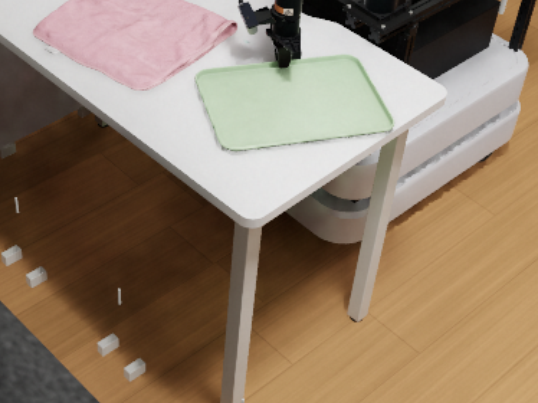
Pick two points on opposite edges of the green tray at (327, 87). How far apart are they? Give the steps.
Real span ≈ 37.1 cm
Opposite edges: (207, 111), (376, 90)
Apparent span = √((376 − 207)² + (111 − 90)²) = 170 px
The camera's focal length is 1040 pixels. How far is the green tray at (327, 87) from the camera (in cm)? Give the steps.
Depth = focal length × real span ÷ apparent span = 1040 × 37.1 ÷ 170 = 227.0 cm
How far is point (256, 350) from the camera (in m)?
2.641
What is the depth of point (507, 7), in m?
3.902
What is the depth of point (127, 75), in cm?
217.0
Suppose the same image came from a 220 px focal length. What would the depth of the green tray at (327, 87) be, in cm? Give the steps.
Depth = focal length × real span ÷ apparent span = 220 × 37.1 ÷ 170 = 48.0 cm
